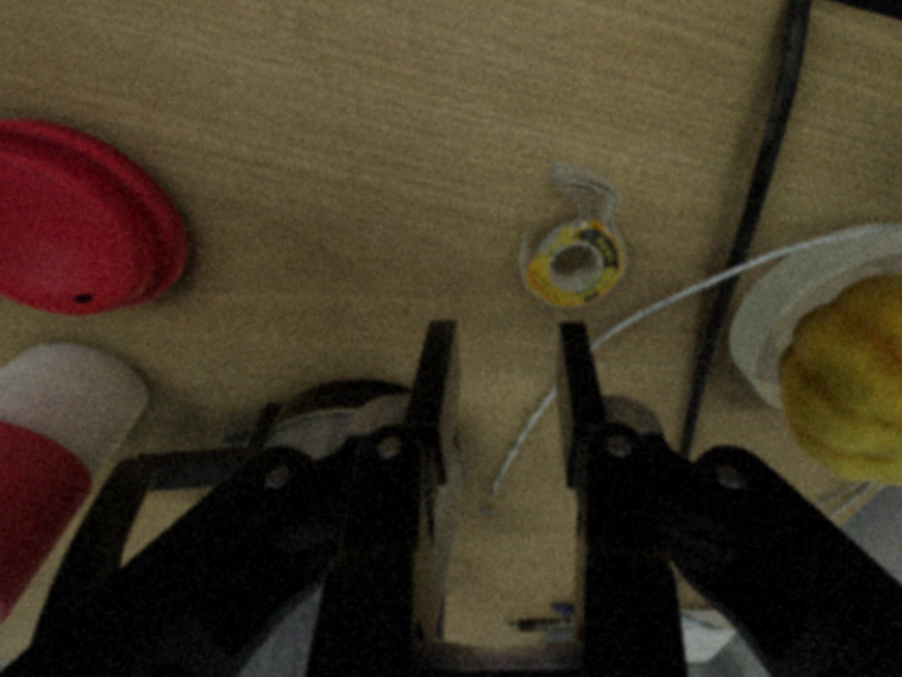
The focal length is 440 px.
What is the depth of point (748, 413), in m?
0.34
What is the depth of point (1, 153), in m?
0.18
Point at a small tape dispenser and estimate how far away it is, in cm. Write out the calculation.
Position in the image: (595, 209)
Edges: (553, 304), (605, 177)
Apparent size = √((605 - 553)² + (304 - 177)²) = 137 px
Real size ≈ 7.3 cm
Distance = focal length × real size / apparent size = 440 × 7.3 / 137 = 23.4 cm
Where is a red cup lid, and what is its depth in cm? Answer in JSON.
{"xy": [9, 218], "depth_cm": 19.1}
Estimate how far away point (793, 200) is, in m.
0.24
